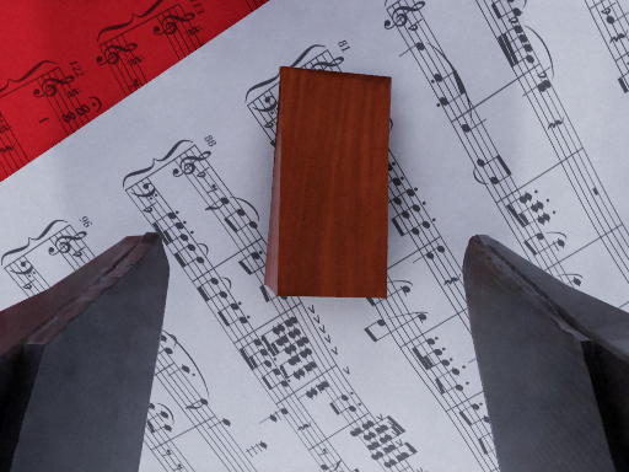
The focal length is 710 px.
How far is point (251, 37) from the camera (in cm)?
18.5
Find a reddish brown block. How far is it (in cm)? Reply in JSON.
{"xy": [315, 196], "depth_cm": 18.2}
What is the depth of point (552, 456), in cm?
10.3
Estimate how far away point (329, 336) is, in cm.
20.4
